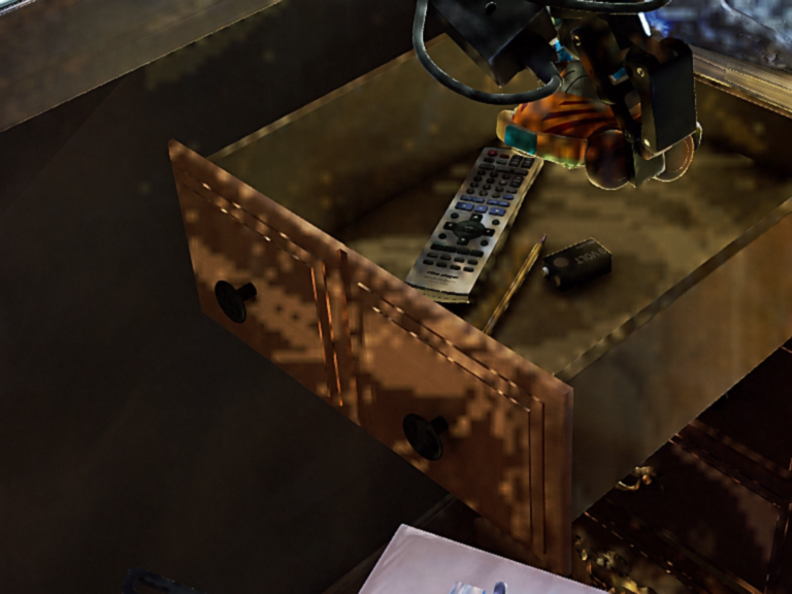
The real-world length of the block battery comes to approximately 2in.
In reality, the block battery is 1in wide.
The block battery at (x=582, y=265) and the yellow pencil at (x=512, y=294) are 2in apart.
